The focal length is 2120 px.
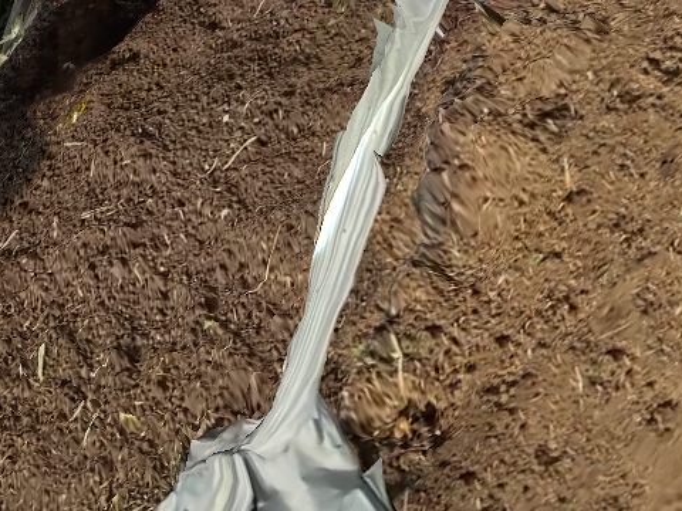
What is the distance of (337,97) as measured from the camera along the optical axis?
1316 millimetres

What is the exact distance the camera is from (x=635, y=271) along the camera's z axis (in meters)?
1.136

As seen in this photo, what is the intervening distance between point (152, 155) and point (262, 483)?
28.6cm

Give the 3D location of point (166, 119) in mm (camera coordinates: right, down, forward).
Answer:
(-113, -88, 1379)

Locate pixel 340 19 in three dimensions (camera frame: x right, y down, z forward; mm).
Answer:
(0, -152, 1362)

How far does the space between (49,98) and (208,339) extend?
0.271 metres

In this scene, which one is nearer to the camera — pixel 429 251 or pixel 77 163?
pixel 429 251

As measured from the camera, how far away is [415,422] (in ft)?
3.832

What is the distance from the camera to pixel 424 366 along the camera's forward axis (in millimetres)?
1180

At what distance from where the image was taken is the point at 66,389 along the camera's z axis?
1297 millimetres

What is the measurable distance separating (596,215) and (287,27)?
302 mm

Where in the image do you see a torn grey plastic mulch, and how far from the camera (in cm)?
(279, 469), 116.0 cm

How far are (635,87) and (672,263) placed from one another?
124 millimetres

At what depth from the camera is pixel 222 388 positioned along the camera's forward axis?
1250 millimetres

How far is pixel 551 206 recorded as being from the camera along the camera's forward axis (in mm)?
1189

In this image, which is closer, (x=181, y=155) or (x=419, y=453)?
(x=419, y=453)

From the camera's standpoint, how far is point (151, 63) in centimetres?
142.5

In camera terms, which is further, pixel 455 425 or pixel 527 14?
pixel 527 14
